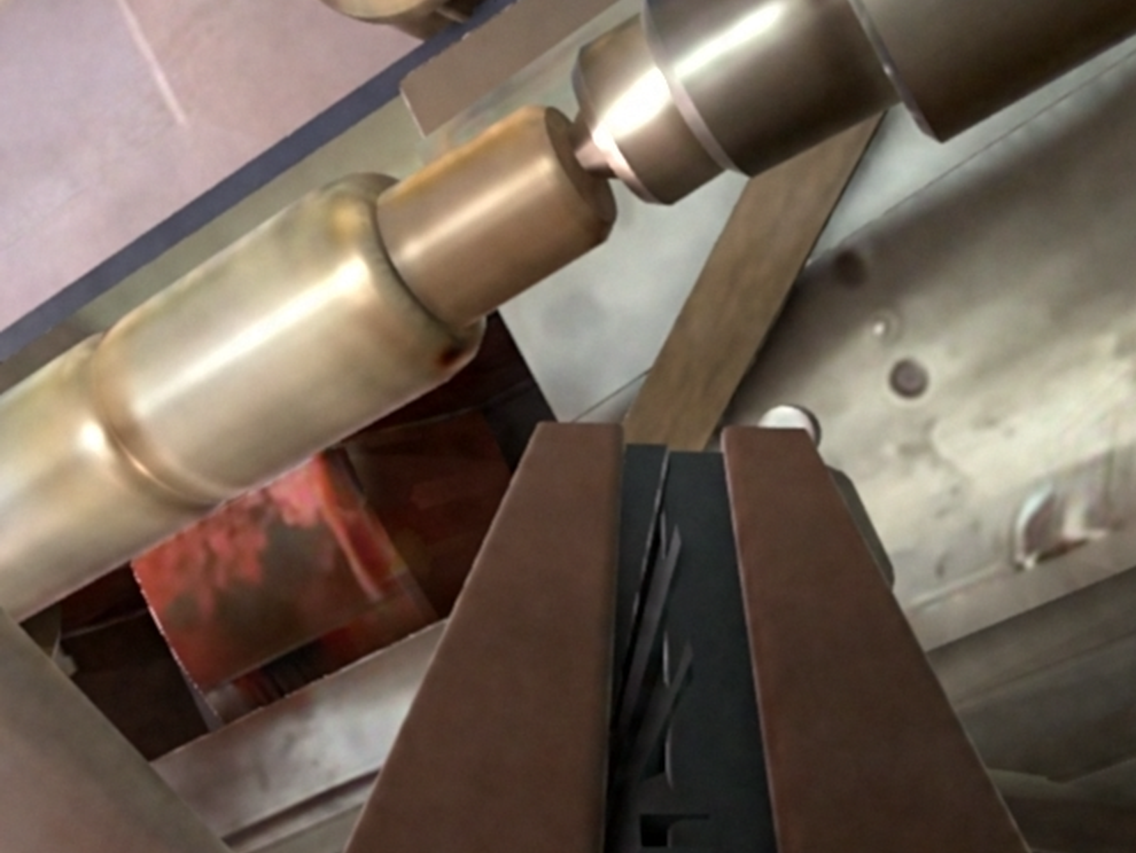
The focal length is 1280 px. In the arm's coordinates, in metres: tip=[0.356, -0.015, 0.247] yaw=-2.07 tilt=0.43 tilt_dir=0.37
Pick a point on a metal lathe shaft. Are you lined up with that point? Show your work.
Metal lathe shaft: at (383, 272)
Where the gripper would land: (1006, 390)
Offset right in the image ≈ -0.084 m
Offset up in the image ≈ 0.023 m
Image right, in the arm's axes = (cos(yaw), sin(yaw)) = (cos(-2.07), sin(-2.07)) = (-0.479, -0.878)
Image up, in the arm's axes = (-sin(yaw), cos(yaw)) = (0.878, -0.479)
Move = offset right * image right + offset up * image up = -0.084 * (-0.479, -0.878) + 0.023 * (0.878, -0.479) = (0.060, 0.063) m
Target = tip + move = (0.356, -0.015) + (0.060, 0.063) = (0.416, 0.048) m
Distance to move = sqrt(0.060^2 + 0.063^2) = 0.087 m
Lined up (within 0.02 m)? 0.087 >= 0.02, so no
